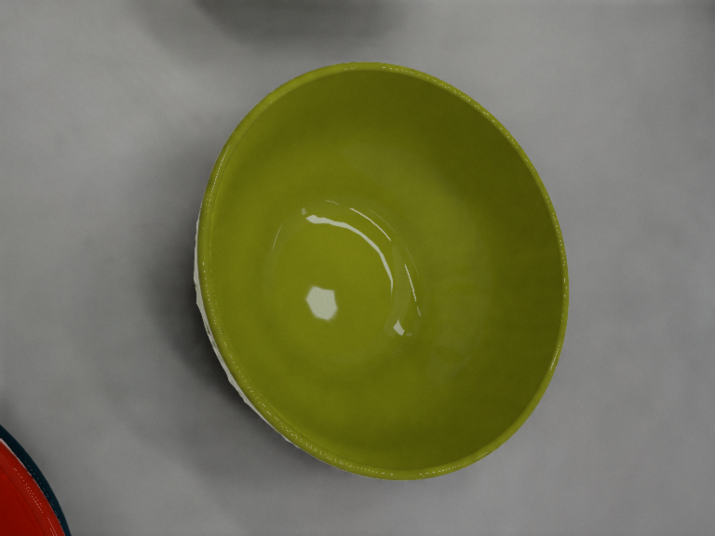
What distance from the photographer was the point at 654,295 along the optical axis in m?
0.291

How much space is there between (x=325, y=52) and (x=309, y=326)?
0.101 metres

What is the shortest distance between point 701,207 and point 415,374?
19.4 cm

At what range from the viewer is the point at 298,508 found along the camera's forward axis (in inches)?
7.94

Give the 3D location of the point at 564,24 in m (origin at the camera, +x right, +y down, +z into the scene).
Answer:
(0.095, -0.112, 0.296)

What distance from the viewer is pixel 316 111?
189 mm

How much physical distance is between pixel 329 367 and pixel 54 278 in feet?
0.280

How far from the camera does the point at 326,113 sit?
0.193m

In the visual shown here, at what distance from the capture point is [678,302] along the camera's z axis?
0.297m

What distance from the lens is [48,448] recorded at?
0.572 feet

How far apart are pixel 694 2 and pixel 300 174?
0.877 feet

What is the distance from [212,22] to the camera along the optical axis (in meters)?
0.218

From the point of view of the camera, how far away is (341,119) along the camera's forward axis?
199 mm

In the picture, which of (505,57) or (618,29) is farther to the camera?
(618,29)

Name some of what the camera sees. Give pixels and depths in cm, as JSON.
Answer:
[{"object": "green bowl", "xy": [430, 330], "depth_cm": 21.9}]

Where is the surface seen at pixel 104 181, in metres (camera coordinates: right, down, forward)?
(-0.076, -0.026, 0.193)
